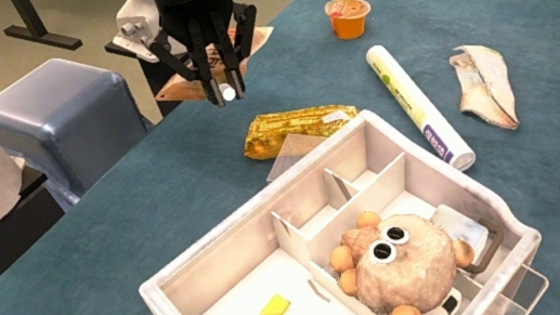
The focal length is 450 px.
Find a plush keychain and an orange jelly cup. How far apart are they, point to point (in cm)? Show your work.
Plush keychain: at (413, 261), depth ≈ 26.4 cm
Orange jelly cup: at (344, 27), depth ≈ 89.6 cm
Gap across the image ≈ 34.7 cm
Depth gap = 89.6 - 26.4 = 63.2 cm
Total distance = √(gap across the image² + depth gap²) = √(34.7² + 63.2²) = 72.1 cm
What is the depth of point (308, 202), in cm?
35.1
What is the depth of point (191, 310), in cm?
30.4
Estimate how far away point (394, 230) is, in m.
0.28
